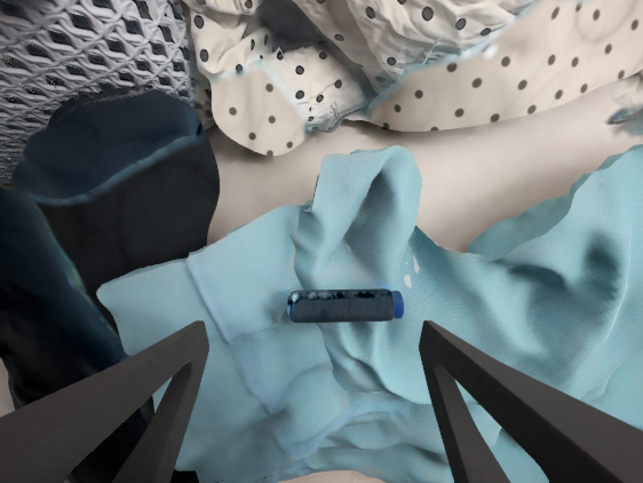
depth reading for the dark thread spool near (383,300) = 15.2 centimetres
more remote of pixel (56,6) and pixel (204,389) = pixel (204,389)
lens-to-pixel (117,258) distance = 19.5 centimetres
